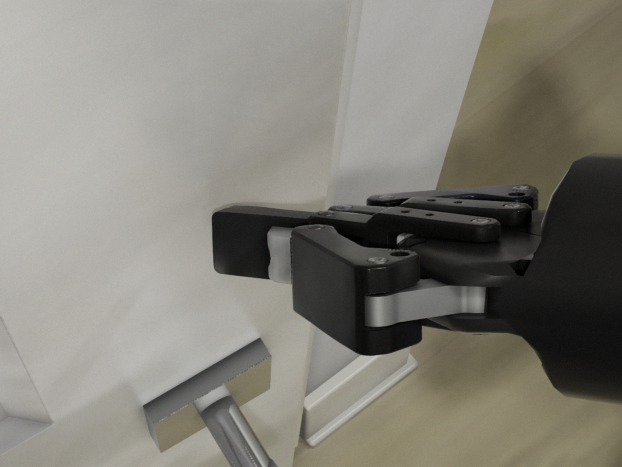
Is the separation between the surface at x=424, y=334 and the camera under 4.2 ft?
[A] Yes
[B] No
=> [B]
Estimate the true distance between the surface at x=424, y=334 and the surface at x=469, y=135.
[A] 0.5 ft
[B] 0.8 ft
=> [B]
What is the distance between the camera and the surface at x=509, y=170?
[A] 6.2 ft
[B] 3.2 ft
=> [A]
Looking at this photo, what's the depth of the surface at x=571, y=359?
[A] 3.2 ft
[B] 1.7 ft
=> [B]
Depth-wise, the surface at x=328, y=94 or the surface at x=486, y=377: which comes first?
[A] the surface at x=486, y=377
[B] the surface at x=328, y=94
=> [B]
How much distance lies between the surface at x=486, y=377 and the surface at x=575, y=387, point to point?
[A] 6.8 ft
[B] 2.7 ft
[C] 1.7 ft
[D] 4.3 ft
=> [D]
How far is the surface at x=509, y=170 to the surface at x=571, y=359?
[A] 1.2 ft
[B] 4.6 ft
[C] 0.6 ft
[D] 2.4 ft
=> [B]
What distance separates the surface at x=575, y=387 from the camera?
[A] 3.3 ft
[B] 1.7 ft
[C] 2.4 ft
=> [B]
